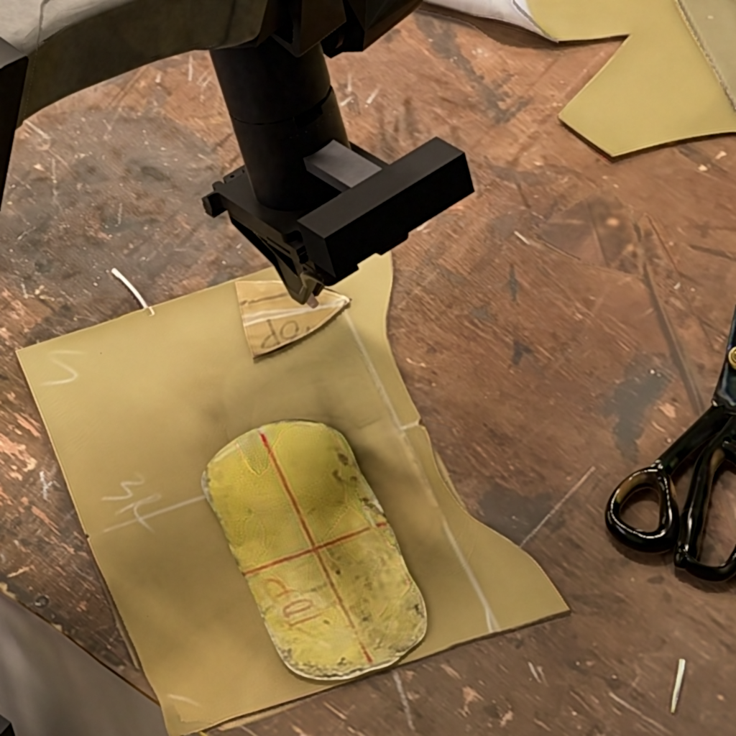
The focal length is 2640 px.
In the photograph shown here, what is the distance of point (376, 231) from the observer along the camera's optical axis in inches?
52.49

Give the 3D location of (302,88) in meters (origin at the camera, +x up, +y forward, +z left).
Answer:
(0.144, 1.358, 0.034)

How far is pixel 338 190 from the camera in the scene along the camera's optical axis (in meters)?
1.36

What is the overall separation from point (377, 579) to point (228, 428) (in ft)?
0.44

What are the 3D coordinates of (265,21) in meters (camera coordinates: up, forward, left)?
(0.169, 1.288, 0.050)

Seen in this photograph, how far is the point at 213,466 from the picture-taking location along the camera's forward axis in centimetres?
150.7

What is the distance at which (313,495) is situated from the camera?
149.6 centimetres

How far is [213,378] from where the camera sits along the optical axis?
154.8 cm

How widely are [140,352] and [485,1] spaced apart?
333mm

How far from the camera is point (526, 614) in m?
1.45

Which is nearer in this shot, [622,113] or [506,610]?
[506,610]

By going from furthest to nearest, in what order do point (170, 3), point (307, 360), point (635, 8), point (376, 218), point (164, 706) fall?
point (635, 8) → point (307, 360) → point (164, 706) → point (376, 218) → point (170, 3)

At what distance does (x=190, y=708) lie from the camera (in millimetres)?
1426

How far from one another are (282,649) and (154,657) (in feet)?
0.23

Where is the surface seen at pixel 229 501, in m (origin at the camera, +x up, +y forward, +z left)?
(-0.076, 1.494, 0.078)

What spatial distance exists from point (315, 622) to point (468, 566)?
0.09m

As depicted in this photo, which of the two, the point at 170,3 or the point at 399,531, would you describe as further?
the point at 399,531

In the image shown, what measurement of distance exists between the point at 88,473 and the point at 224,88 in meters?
0.27

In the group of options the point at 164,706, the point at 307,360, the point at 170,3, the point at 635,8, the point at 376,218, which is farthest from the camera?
the point at 635,8

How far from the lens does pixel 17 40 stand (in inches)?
45.07

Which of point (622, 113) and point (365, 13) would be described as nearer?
point (365, 13)

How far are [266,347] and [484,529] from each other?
0.18m

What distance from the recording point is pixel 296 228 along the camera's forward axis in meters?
1.39
